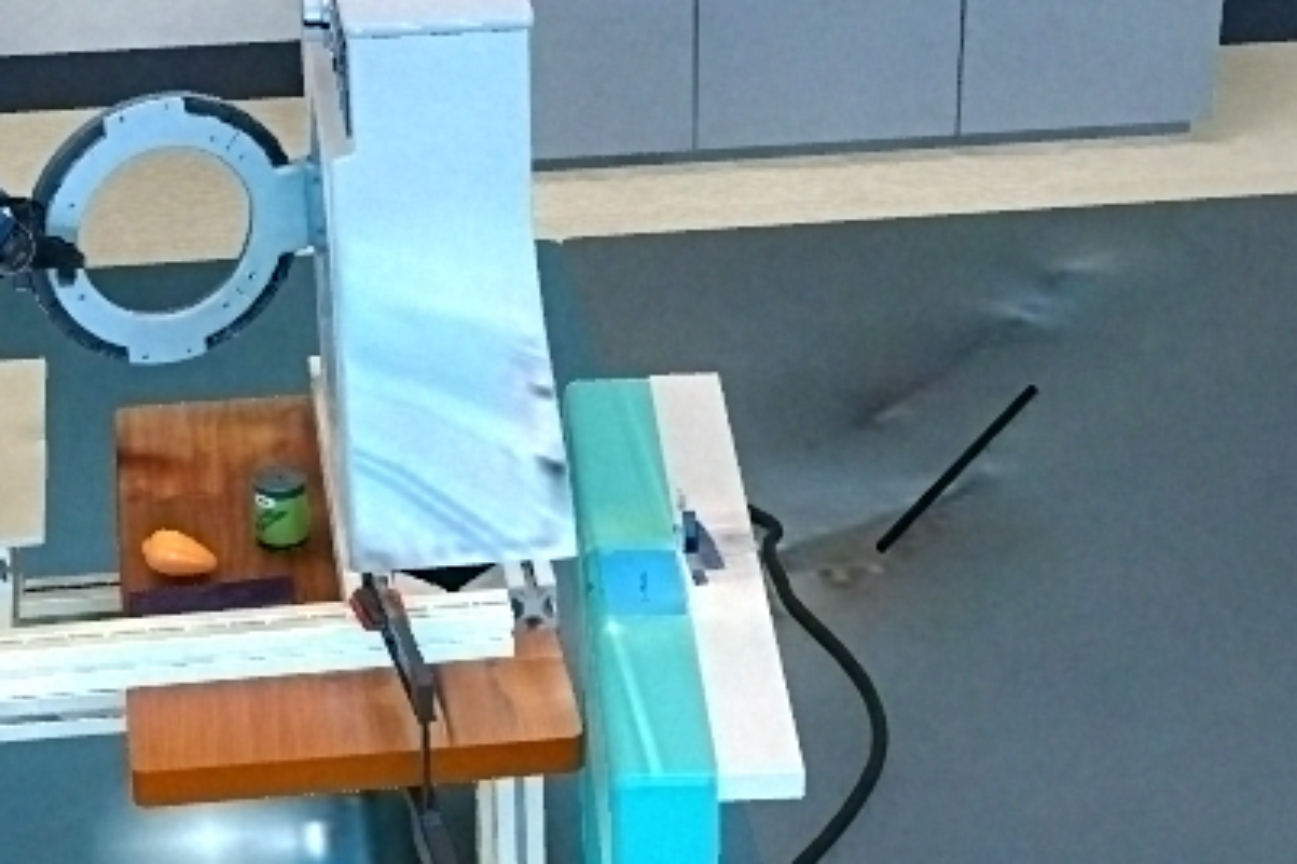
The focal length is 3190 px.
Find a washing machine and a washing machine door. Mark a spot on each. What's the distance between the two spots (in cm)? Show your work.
Washing machine: at (405, 451), depth ≈ 237.9 cm
Washing machine door: at (124, 189), depth ≈ 252.8 cm
Offset across the image ≈ 31.8 cm
Depth offset = 252.8 - 237.9 = 14.9 cm
Total distance = sqrt(offset across the image^2 + depth offset^2) = sqrt(31.8^2 + 14.9^2) = 35.1 cm
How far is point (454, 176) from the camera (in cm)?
227.6
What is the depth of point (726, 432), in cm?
261.2
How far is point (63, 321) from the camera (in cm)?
256.6
